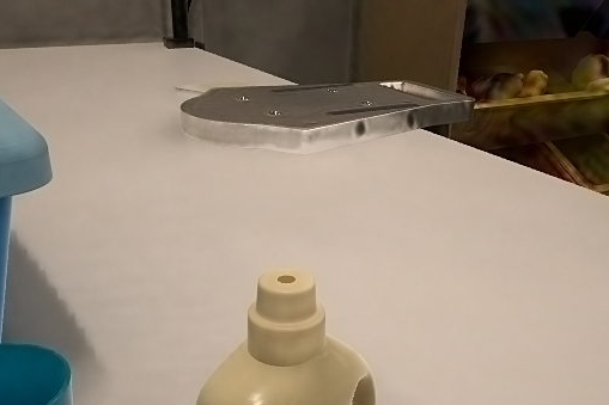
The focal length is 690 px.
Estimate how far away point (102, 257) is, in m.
0.372
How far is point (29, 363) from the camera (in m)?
0.191
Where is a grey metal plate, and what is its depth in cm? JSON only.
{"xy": [300, 133], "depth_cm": 55.0}
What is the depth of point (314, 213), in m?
0.439
